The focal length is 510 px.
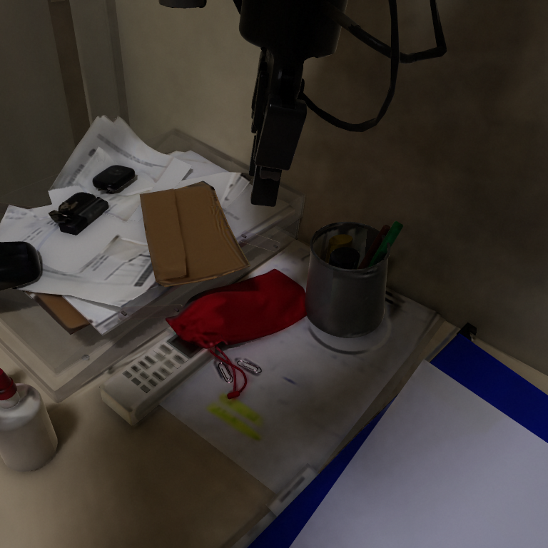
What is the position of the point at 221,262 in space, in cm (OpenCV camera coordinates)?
(-5.5, -1.2, 54.0)

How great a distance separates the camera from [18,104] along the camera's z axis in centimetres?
101.5

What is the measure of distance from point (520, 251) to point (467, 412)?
0.552 feet

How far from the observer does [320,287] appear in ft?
1.776

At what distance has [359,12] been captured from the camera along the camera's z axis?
19.88 inches

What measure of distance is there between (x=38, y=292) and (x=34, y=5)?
1.744ft

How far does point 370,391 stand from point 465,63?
320mm

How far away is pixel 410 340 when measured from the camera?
570mm

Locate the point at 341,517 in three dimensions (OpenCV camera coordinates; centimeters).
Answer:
(5.1, 18.6, 39.2)

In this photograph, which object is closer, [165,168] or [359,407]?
[359,407]

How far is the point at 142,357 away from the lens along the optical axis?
0.500 metres

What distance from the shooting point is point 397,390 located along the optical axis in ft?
1.703

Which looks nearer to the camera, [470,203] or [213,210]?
[470,203]

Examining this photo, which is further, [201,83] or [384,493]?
[201,83]

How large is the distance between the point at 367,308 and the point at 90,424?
0.296 m

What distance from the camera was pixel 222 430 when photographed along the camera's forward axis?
47.0cm

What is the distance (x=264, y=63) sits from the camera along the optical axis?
0.408 metres
